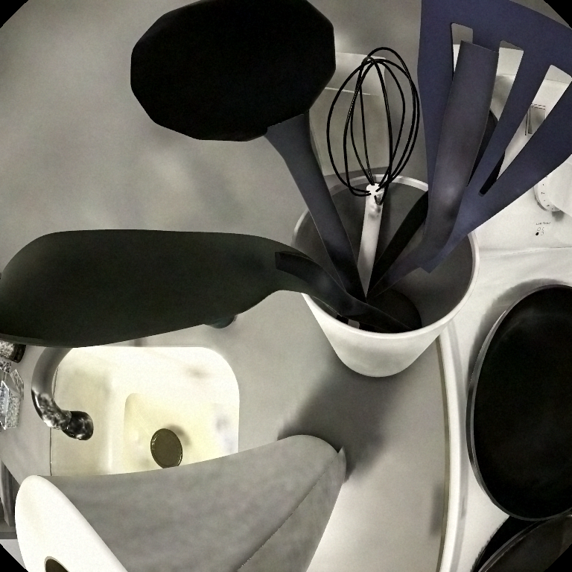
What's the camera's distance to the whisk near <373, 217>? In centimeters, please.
The camera is 17.1 cm from the whisk near <373, 217>.
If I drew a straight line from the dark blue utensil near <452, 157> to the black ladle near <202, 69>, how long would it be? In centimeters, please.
Around 11.0 cm.
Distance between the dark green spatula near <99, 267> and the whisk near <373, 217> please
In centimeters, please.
Close to 16.2 cm.
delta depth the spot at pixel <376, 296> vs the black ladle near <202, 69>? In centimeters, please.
Around 24.2 cm, I think.
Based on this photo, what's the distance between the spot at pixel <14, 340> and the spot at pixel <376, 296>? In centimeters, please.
~33.0 cm
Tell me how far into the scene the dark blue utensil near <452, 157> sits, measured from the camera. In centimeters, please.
9.1 cm.
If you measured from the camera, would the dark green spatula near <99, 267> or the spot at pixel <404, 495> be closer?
The dark green spatula near <99, 267> is closer to the camera.
